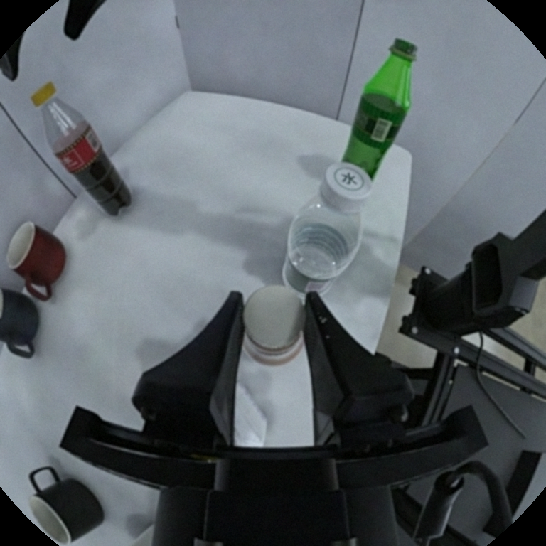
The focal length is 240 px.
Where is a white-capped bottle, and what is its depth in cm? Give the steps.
Pixel: (283, 310)
Opposite edges: (251, 338), (296, 293)
Span in the image = √((296 - 251)² + (338 - 293)²) = 64 px
Real span ≈ 3.1 cm
Depth = focal length × real span / span in the image = 240 × 3.1 / 64 = 11.6 cm
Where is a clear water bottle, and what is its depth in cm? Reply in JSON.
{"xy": [333, 233], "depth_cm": 15.6}
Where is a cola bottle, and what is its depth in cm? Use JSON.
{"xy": [88, 165], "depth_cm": 21.9}
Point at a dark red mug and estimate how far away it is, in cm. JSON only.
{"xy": [46, 257], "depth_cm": 24.3}
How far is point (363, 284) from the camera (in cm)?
29.6
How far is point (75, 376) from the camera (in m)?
0.237
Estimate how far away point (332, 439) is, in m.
0.065
